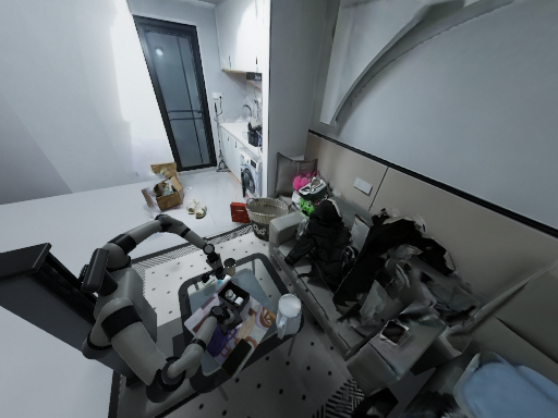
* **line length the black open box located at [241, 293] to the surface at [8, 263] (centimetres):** 100
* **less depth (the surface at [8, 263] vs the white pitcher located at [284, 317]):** surface at [8, 263]
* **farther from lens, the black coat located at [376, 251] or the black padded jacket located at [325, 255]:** black padded jacket
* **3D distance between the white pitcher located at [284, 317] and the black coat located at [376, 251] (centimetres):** 74
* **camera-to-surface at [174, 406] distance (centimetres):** 105
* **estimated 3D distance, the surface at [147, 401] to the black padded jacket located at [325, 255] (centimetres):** 139
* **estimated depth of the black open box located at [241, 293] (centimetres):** 126
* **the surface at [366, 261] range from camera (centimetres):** 120
